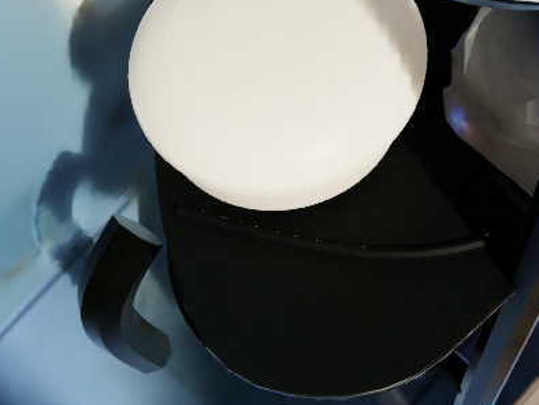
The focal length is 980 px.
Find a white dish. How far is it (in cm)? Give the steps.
Location: (249, 116)
Edges: (140, 23), (403, 128)
Size in the image = sqrt((403 - 140)**2 + (128 - 23)**2) = 283 px
True size ~ 9.7 cm
Depth = focal length * true size / size in the image = 980 * 9.7 / 283 = 33.6 cm
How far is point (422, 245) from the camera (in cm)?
33.9
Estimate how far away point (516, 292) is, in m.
0.330
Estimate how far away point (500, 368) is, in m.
0.404
